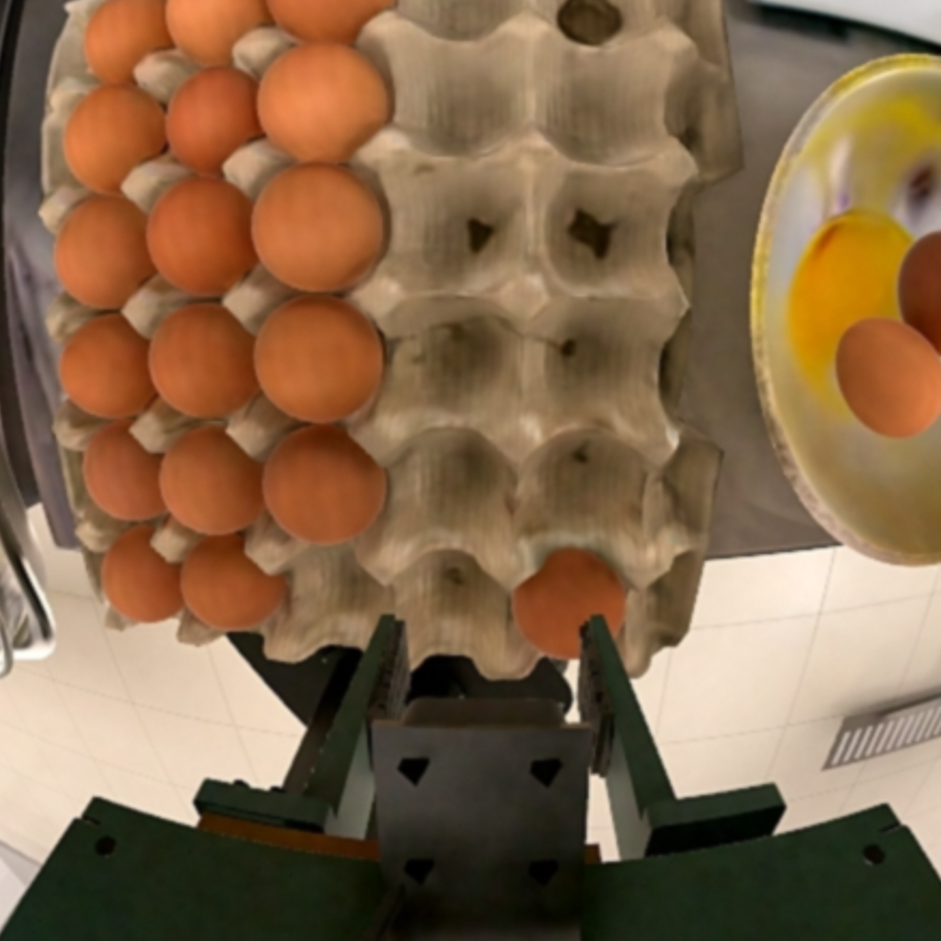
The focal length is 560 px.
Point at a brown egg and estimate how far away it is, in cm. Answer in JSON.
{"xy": [327, 495], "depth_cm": 18.3}
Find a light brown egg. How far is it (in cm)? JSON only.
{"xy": [886, 394], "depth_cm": 17.9}
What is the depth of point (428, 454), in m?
0.23
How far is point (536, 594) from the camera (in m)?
0.20
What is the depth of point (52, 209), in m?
0.17
